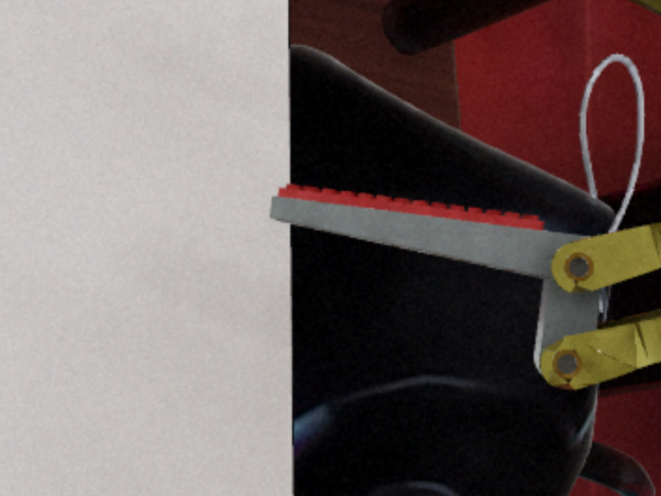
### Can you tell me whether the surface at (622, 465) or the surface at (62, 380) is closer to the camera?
The surface at (62, 380).

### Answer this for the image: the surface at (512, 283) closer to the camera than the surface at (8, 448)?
No.

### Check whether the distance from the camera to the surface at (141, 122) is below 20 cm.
No.

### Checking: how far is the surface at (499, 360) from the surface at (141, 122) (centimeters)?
29.9 cm.

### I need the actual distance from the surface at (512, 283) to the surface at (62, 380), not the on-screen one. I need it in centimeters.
33.3 cm.

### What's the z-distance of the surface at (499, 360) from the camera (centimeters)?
66.6 cm.

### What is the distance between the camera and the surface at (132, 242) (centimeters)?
39.6 cm.

